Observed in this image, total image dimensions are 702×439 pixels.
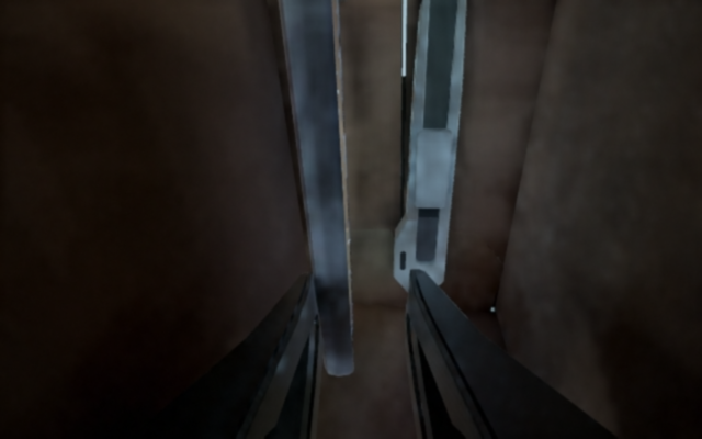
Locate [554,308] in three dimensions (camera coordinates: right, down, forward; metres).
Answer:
(0.069, 0.031, 0.116)

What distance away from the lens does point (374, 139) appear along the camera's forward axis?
15.1 centimetres

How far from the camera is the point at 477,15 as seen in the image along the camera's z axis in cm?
12.3

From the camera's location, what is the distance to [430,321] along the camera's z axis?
0.070 metres

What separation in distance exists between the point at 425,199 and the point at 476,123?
3.8 cm

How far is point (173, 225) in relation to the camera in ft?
0.258

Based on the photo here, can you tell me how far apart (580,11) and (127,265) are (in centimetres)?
13.7

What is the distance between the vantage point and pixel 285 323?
0.071m

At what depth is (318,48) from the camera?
0.066m

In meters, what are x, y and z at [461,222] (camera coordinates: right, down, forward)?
(0.054, 0.001, 0.166)

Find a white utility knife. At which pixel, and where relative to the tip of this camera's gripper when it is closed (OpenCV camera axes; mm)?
(431, 202), offset (32, -28, 45)

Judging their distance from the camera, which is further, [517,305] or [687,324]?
[517,305]

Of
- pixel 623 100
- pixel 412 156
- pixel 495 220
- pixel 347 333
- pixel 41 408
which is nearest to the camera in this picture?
pixel 41 408

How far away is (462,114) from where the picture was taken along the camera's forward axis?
0.462ft

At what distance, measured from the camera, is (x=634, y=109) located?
3.05 inches

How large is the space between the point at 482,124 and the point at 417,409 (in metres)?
0.111

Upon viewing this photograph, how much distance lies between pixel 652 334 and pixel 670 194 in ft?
0.095

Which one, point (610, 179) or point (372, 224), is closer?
point (610, 179)
